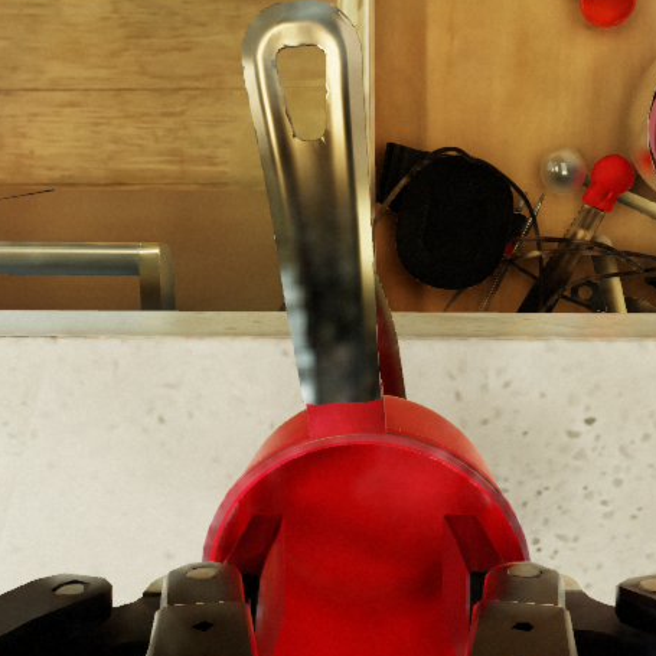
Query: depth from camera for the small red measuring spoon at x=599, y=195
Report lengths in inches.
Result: 14.0 in
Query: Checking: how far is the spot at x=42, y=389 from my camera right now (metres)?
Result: 0.245 m
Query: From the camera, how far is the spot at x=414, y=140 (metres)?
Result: 0.363 m
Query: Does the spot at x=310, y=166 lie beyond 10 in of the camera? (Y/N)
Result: N
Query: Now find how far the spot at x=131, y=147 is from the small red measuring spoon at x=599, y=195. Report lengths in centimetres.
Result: 90.8 cm
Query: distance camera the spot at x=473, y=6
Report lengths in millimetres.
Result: 345 mm
